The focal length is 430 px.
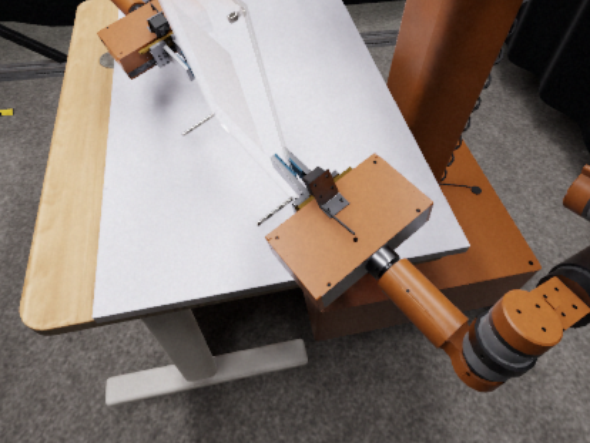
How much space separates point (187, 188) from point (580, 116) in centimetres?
144.2

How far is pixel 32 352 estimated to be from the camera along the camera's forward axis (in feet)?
3.930

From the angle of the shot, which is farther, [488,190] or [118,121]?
[488,190]

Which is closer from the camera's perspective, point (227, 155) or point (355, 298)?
point (227, 155)

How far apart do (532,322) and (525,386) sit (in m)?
1.015

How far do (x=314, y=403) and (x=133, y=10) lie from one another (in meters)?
0.989

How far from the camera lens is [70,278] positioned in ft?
1.910

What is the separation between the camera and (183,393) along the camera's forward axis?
3.776 feet

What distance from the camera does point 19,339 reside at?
1215mm

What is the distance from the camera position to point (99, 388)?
1154mm

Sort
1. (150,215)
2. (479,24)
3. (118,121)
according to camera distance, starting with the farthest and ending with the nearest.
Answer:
(118,121) → (479,24) → (150,215)

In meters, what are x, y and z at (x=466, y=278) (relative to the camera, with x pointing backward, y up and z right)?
(-1.045, -0.131, 0.410)

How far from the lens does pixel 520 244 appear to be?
1098mm

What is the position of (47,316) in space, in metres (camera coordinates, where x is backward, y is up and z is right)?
(-0.554, -0.118, -0.314)

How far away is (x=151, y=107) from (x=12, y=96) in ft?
4.658

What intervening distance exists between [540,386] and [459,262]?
1.392ft

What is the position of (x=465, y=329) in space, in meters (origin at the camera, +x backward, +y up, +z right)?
(-0.402, -0.096, 0.154)

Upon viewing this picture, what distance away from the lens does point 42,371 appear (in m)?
1.173

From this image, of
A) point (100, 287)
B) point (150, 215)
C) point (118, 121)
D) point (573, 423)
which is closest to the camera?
point (100, 287)

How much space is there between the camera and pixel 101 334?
4.029ft

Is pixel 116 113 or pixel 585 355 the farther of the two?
pixel 585 355

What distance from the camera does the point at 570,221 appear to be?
1458 millimetres

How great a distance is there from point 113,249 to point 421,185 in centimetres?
45.7
